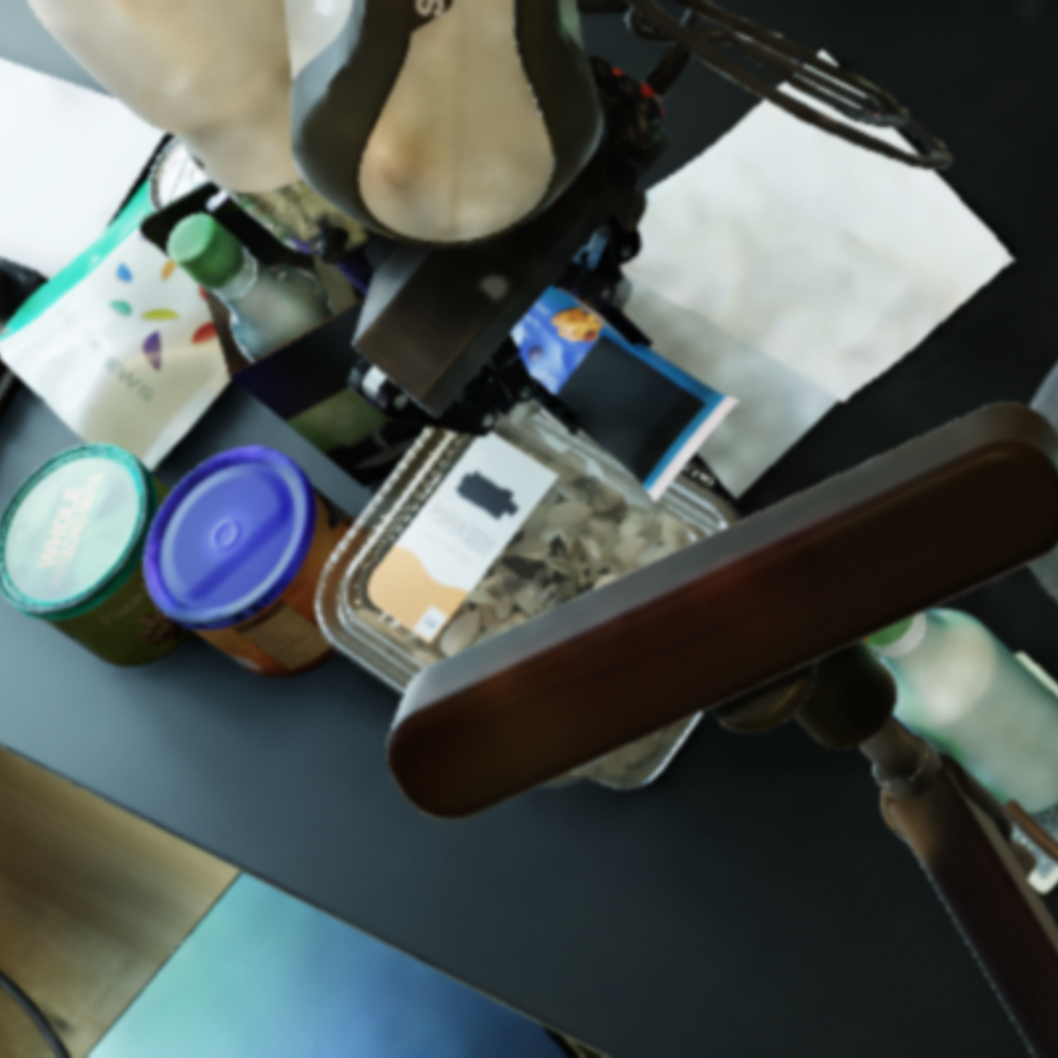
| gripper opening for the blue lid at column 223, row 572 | 0.1 m |
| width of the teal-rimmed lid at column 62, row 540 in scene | 0.1 m |
